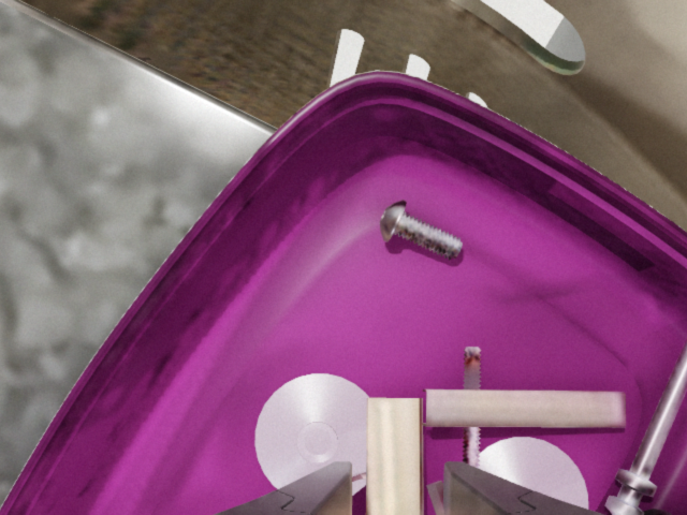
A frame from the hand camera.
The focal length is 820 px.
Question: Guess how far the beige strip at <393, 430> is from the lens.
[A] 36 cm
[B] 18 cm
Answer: B

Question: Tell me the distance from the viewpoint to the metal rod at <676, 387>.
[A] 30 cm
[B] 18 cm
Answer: B

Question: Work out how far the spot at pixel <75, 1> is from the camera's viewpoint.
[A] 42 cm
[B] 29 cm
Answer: B

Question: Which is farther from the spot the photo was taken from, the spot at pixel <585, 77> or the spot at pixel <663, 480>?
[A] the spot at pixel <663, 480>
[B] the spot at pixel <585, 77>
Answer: B

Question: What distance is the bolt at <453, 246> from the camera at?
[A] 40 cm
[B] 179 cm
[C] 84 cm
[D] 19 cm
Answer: D

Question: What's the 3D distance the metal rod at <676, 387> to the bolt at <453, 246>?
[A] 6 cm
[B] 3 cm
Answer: A

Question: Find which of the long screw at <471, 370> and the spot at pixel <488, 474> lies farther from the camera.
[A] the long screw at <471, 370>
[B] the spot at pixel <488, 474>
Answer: A

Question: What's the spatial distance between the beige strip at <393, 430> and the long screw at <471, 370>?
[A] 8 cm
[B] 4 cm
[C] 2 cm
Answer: C

